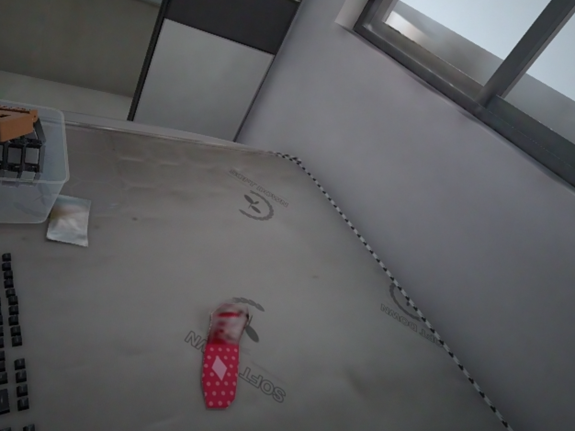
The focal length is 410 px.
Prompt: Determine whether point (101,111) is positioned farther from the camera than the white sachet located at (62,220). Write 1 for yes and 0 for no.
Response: 1

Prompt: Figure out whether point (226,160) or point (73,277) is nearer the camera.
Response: Point (73,277).

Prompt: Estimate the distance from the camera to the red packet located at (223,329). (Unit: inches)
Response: 34.7 in.

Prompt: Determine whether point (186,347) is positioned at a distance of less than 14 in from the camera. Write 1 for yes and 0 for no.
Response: 0

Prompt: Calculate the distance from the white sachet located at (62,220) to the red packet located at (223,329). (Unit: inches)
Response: 17.1 in.

